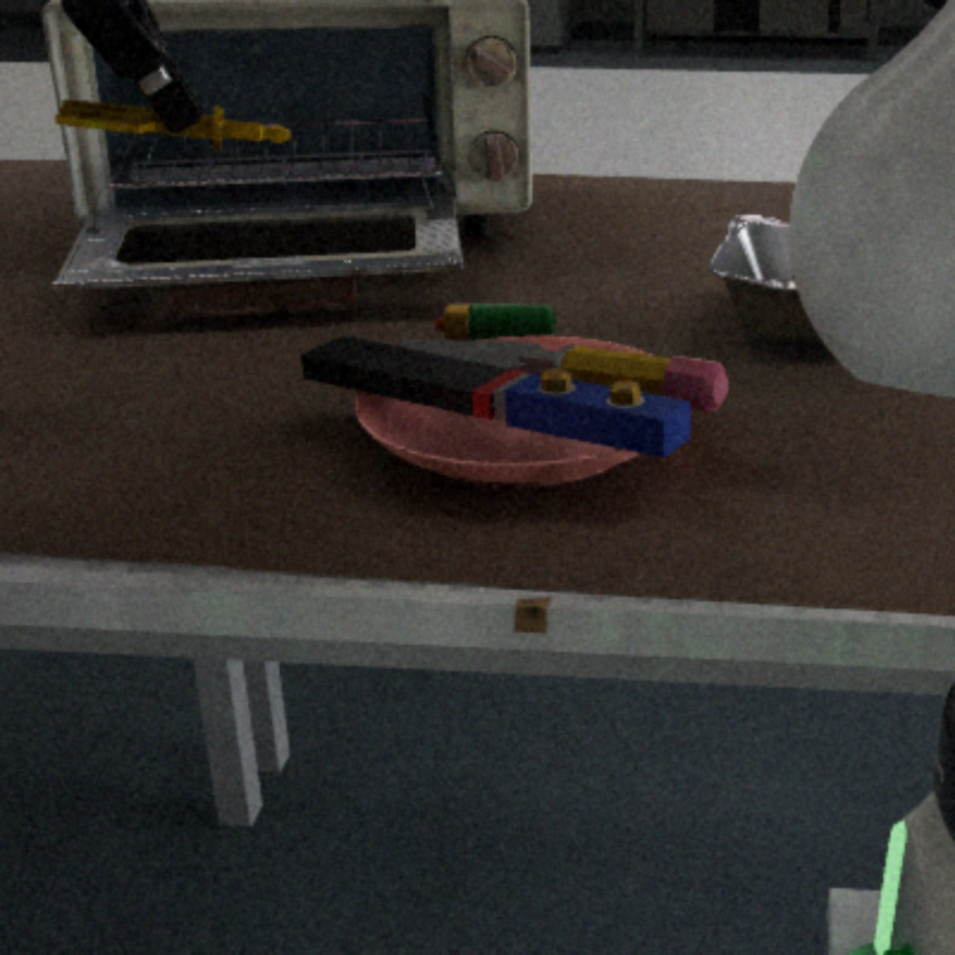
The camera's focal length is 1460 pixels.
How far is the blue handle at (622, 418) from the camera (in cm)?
82.7
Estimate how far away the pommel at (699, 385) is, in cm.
82.1
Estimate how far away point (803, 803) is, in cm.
174.8
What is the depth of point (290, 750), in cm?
184.1
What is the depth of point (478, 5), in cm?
113.7
